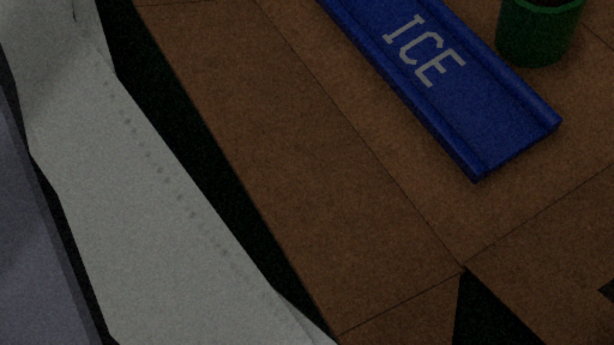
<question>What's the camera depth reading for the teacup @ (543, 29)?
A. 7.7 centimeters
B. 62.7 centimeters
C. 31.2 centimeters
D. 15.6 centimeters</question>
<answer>C</answer>
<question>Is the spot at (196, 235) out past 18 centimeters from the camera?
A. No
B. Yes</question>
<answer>B</answer>
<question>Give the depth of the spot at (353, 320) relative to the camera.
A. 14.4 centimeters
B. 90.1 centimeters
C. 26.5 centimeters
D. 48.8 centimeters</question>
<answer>C</answer>
